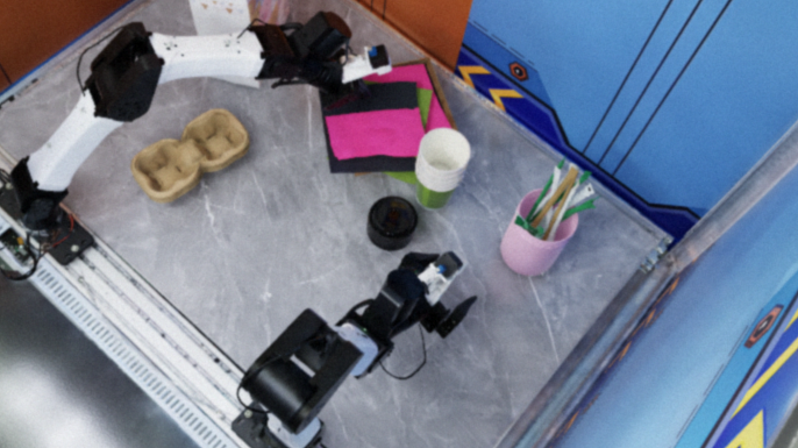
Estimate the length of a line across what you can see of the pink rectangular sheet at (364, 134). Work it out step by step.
True span ≈ 18.1 cm
Endpoints: (329, 136), (424, 132)
Span in the image = √((424 − 329)² + (136 − 132)²) = 95 px
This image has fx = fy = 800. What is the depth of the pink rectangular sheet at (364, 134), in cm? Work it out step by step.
Distance = focal length × true span ÷ span in the image = 800 × 18.1 ÷ 95 = 152.4 cm
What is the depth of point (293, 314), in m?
1.418
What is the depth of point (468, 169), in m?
1.582
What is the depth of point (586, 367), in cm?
147.0
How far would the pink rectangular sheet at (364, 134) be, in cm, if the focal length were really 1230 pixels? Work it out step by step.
Distance = focal length × true span ÷ span in the image = 1230 × 18.1 ÷ 95 = 234.3 cm
